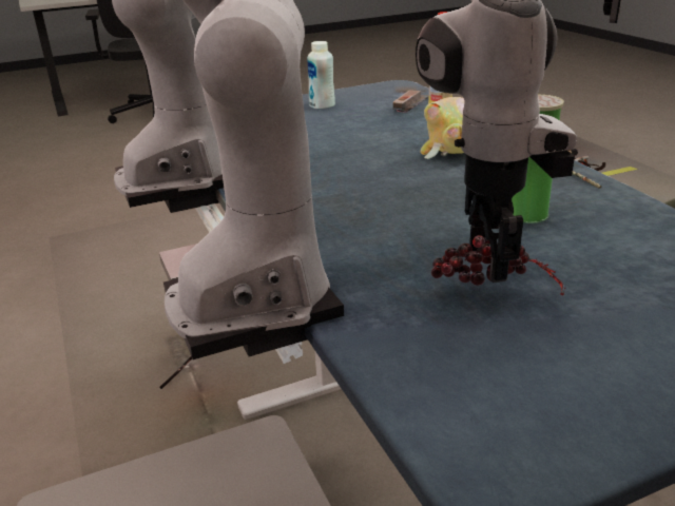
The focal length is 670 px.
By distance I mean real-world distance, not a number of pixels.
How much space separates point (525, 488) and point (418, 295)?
1.130ft

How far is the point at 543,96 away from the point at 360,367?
55.0 cm

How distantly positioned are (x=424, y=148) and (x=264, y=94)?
752 mm

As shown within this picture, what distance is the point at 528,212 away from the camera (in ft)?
3.59

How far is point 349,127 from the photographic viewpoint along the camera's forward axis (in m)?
1.57

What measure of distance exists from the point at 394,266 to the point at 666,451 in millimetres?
448

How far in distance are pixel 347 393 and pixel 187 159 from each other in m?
0.65

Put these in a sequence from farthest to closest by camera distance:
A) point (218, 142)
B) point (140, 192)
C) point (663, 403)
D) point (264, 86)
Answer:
point (140, 192) → point (218, 142) → point (663, 403) → point (264, 86)

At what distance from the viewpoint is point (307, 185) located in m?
0.84

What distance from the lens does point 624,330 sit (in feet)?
2.75

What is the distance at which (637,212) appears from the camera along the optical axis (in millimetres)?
1123

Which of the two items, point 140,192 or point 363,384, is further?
point 140,192

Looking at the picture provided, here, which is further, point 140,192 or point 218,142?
point 140,192

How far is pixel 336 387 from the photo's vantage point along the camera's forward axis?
2033 millimetres

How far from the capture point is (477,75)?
748 millimetres

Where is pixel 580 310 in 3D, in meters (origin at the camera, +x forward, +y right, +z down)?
(0.879, 0.317, 0.075)

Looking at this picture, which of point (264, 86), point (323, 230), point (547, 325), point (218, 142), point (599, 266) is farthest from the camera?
point (323, 230)

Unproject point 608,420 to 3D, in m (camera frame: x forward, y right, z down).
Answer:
(0.701, 0.281, 0.174)

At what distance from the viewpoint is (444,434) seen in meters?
0.69

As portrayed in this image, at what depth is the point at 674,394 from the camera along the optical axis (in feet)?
2.40

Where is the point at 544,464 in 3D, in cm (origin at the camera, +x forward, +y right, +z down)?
(65.2, 20.0, 20.4)

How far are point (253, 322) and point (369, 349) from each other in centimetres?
15.0

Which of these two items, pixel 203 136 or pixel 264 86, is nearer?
pixel 264 86
